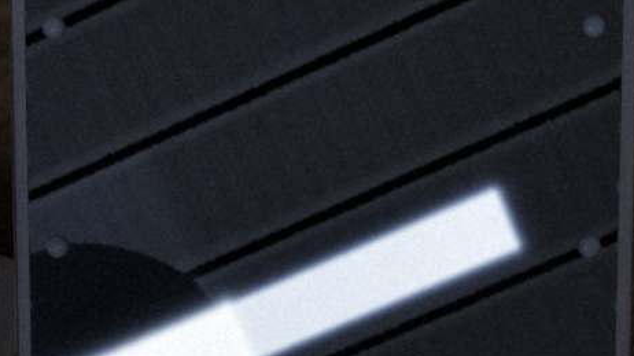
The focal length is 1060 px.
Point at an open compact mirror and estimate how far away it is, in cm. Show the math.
Location: (224, 216)
Edge pixels: (14, 274), (632, 274)
Size in pixels = 632 - 14 = 618 px
Physical size ~ 6.3 cm
Depth = focal length * physical size / size in pixels = 1060 * 6.3 / 618 = 10.8 cm
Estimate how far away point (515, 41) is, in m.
0.106
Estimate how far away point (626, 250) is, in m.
0.107
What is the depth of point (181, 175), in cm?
10.7
